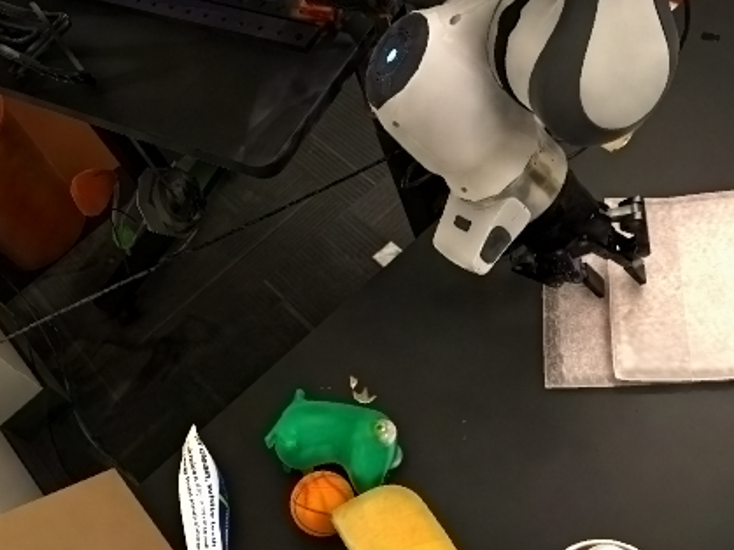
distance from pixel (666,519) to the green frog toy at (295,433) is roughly 34.5cm
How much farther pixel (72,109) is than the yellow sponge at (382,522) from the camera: 24.7cm.
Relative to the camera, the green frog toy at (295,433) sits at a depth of 77.1cm.
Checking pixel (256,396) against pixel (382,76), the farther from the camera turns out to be pixel (256,396).
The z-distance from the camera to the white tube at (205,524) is 77.8cm.
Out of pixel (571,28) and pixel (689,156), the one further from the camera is pixel (689,156).
